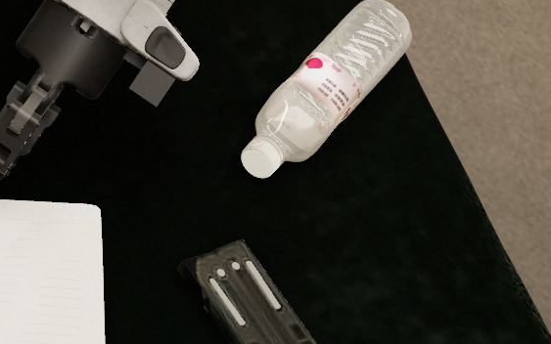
If I drew a straight line from the clear plastic water bottle seen at column 361, row 49 to the spot at column 107, row 207, how long would it be in feet?
Answer:
About 0.9 feet
Depth to the clear plastic water bottle seen at column 361, row 49, please. (Unit: feet)
Answer:
About 6.8 feet
What distance is the spot at column 482, row 227 from the camera at in feet?
Answer:
About 6.9 feet
Is the spot at column 54, row 94 nearer to the point the photo was taken from than the spot at column 451, row 194? Reply YES or NO.
Answer:
YES
